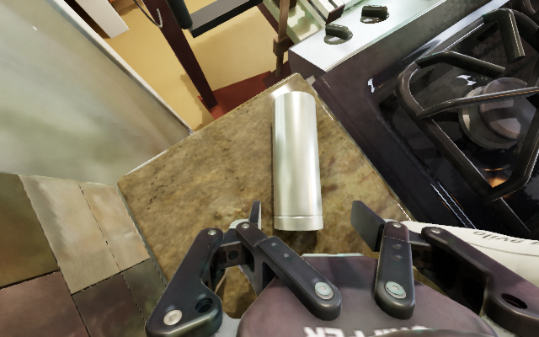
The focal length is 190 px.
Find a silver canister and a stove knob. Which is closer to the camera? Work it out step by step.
Silver canister: at (303, 216), depth ≈ 19.3 cm
Stove knob: at (370, 17), depth ≈ 31.4 cm
Comparison: 19.3 < 31.4
Closer to the camera: silver canister
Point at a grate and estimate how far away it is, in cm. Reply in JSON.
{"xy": [519, 176], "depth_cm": 19.6}
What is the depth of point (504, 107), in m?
0.234
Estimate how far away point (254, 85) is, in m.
1.098
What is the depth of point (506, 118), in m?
0.232
